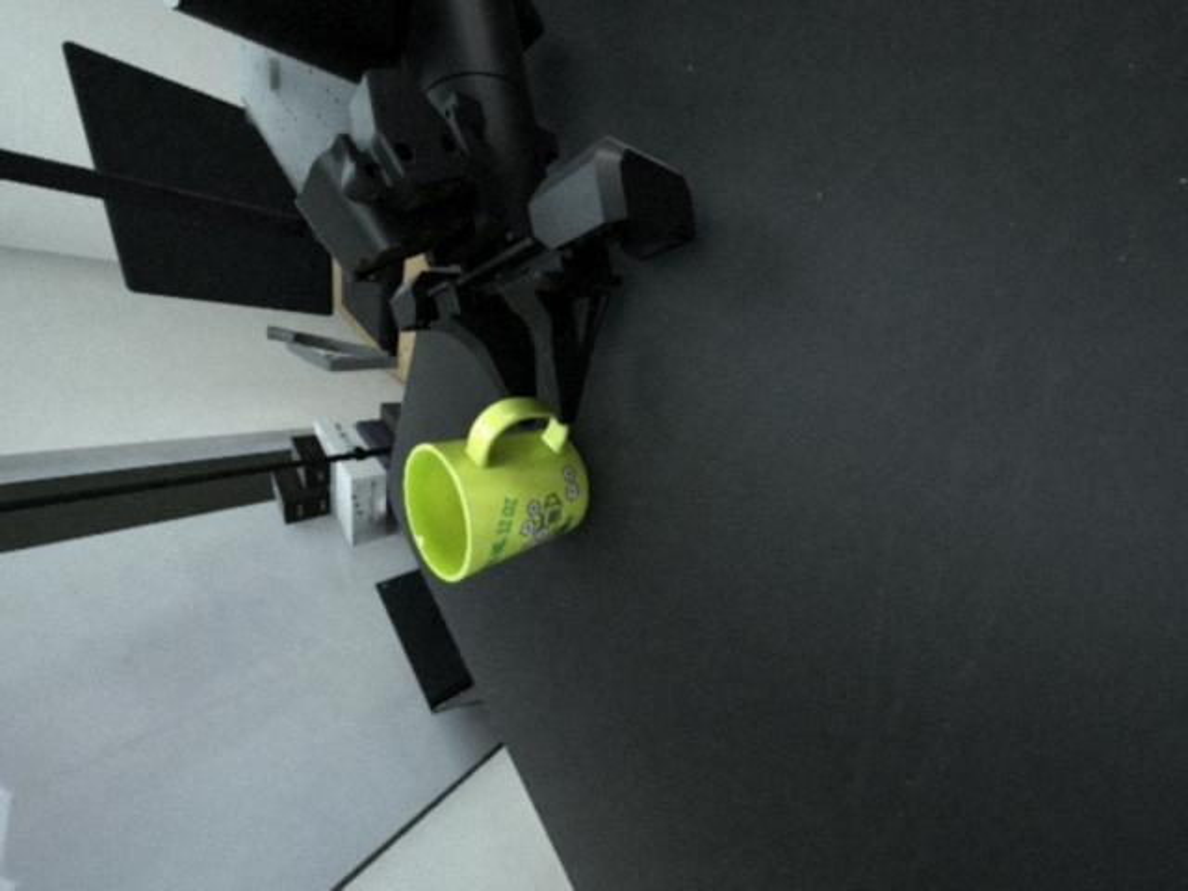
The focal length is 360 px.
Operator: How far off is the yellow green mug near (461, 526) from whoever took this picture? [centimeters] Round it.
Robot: 27 centimetres
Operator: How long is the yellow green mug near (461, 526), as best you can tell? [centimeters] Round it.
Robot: 12 centimetres
